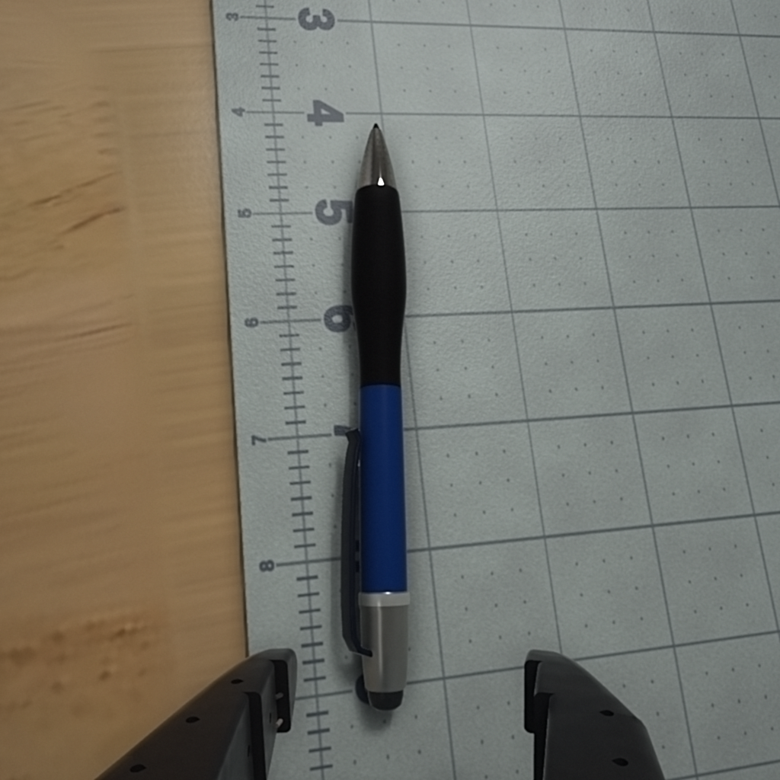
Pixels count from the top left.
- Along the approach direction, how far must the gripper still advance to reach point [65, 511]? Answer in a sentence.
- Point [65, 511] is 3.1cm ahead.
- Along the approach direction, how far must the gripper still advance to reach the pen seen at [377, 370]? Answer in a sentence.
- The pen seen at [377, 370] is 4.0cm ahead.
- Along the approach direction, how far must the gripper still advance to reach point [4, 85]? Answer in a sentence.
- Point [4, 85] is 6.4cm ahead.
